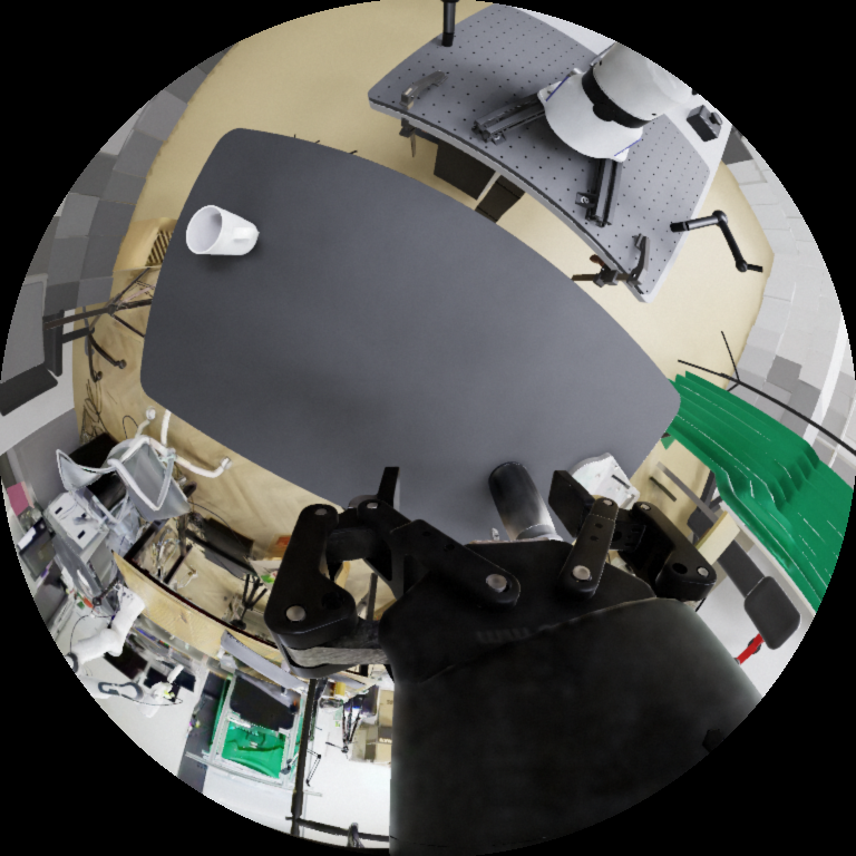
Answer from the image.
Calculate the tool-frame translation, excluding approach, that aligns the gripper with the tall lidded container located at 526,504. [millimetres] Answer in JSON. Use signs: + is right and up. Answer: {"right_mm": 160, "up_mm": -201}
Fingertips to the spot at 466,324, what's the distance? [millimetres] Answer in JSON. Answer: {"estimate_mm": 405}
Give the along-axis distance from the fingertip plane to the tall lidded container located at 526,504. [millimetres] Answer in JSON. Answer: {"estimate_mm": 285}
Figure out if the end effector must move up or down in its own image frame to point at the spot at 328,319. Answer in JSON. Answer: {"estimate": "up"}
Along the tool's pointing axis, how far past the tip is the spot at 474,414? [millimetres] Answer in JSON. Answer: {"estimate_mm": 410}
